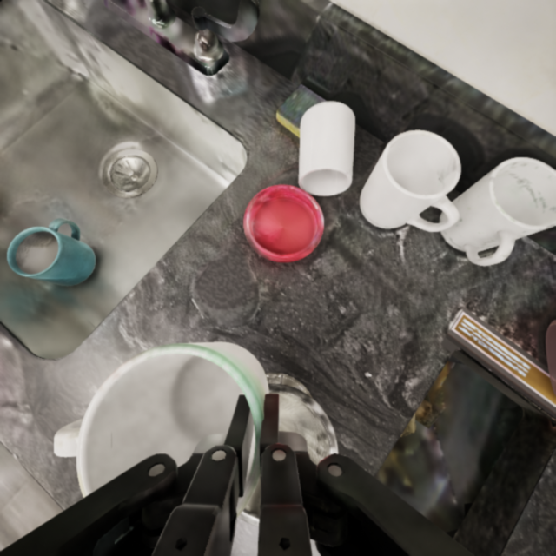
Prompt: Which sits further from the lens, point (x=67, y=241) or the round red dish seen at (x=274, y=212)?
Response: Point (x=67, y=241).

Prompt: What distance is the white mug seen at (x=390, y=195) from the camera at in inches?
Response: Around 10.5 inches.

Prompt: What's the camera depth reading for the teal mug seen at (x=28, y=251) in inches?
Response: Around 16.4 inches.

